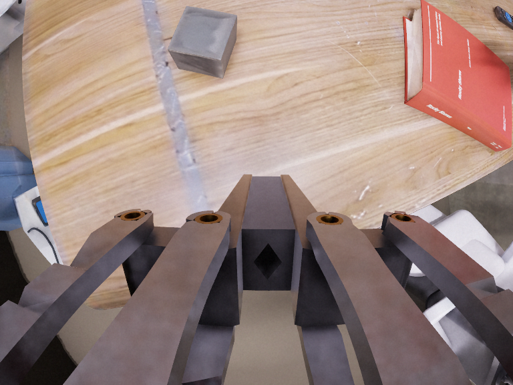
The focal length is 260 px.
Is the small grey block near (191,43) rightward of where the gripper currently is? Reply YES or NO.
NO
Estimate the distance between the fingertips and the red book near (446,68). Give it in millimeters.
330 mm
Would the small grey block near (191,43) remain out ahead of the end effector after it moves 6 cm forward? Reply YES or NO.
YES
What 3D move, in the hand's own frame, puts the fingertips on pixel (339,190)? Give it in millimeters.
right 89 mm, down 43 mm and forward 167 mm
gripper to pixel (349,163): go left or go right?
right
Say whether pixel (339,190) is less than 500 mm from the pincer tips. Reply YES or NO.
YES
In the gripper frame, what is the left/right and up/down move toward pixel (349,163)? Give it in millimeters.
right 102 mm and down 11 mm
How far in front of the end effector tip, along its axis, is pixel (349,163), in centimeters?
17.4 cm
